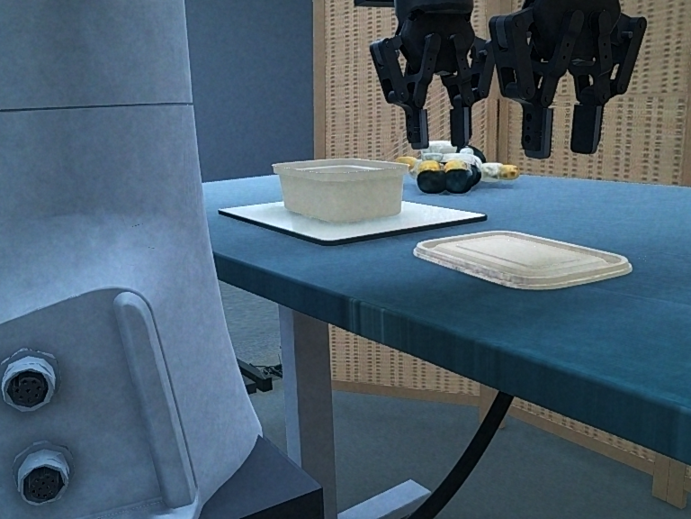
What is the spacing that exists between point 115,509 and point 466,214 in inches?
24.94

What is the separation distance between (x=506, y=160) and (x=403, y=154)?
27.1cm

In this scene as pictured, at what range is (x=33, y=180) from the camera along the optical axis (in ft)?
0.67

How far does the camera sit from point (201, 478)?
9.25 inches

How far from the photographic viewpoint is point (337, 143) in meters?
1.86

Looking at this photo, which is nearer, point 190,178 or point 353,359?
point 190,178

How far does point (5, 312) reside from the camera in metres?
0.20

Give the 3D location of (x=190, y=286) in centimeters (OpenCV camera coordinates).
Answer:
(-5.5, 0.9, 24.3)

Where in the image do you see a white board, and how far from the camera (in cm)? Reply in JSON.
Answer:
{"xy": [292, 221], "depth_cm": 80.8}

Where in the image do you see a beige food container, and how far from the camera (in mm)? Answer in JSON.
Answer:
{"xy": [331, 199], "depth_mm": 771}

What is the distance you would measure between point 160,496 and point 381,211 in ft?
1.96

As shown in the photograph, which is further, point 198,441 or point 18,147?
point 198,441

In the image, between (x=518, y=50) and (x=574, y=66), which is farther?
(x=574, y=66)

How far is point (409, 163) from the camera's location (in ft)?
3.60

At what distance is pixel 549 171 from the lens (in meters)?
1.60

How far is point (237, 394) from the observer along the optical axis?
0.27 metres

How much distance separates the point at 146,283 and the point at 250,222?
61.7cm

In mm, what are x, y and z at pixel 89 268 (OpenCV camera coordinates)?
(-79, 3, 211)

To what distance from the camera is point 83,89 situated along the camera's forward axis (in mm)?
208
